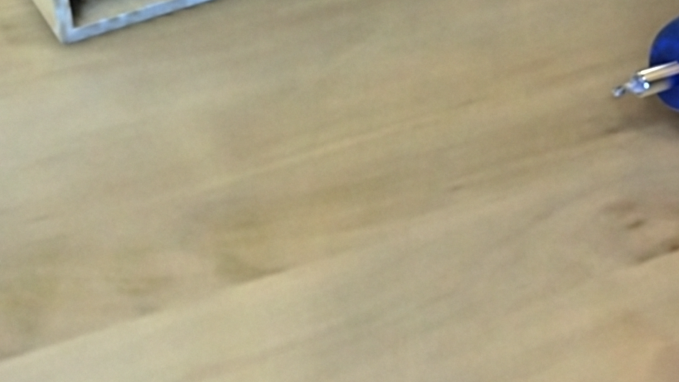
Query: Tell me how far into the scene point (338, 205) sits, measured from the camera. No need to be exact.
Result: 35 cm
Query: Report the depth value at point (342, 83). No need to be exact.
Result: 40 cm
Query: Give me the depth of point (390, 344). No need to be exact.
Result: 31 cm
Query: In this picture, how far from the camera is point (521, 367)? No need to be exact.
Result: 30 cm
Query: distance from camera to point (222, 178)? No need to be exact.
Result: 36 cm
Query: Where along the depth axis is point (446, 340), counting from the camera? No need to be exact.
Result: 31 cm
